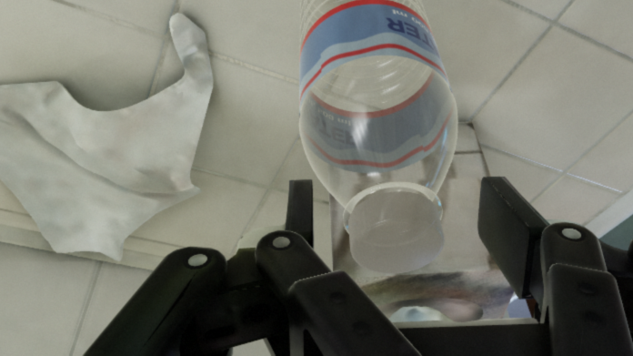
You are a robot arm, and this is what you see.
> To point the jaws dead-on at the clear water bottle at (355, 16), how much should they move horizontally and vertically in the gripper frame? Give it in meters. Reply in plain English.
Aligning the claw with the clear water bottle at (355, 16) in the gripper's frame takes 0.009 m left and 0.056 m up.
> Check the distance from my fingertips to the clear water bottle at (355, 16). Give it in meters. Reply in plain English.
The gap between the jaw tips and the clear water bottle at (355, 16) is about 0.074 m.
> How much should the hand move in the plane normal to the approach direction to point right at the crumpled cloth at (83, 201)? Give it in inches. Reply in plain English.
To line the gripper up with the crumpled cloth at (83, 201) in its own frame, it should move 8.2 in left and 4.0 in down.
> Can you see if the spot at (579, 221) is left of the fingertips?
no
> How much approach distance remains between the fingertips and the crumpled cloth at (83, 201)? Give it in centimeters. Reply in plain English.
The approach depth from the fingertips to the crumpled cloth at (83, 201) is about 22.9 cm.
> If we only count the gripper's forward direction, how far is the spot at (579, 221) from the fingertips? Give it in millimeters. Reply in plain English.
Looking down the gripper's axis, the fingertips are behind the spot at (579, 221) by 267 mm.
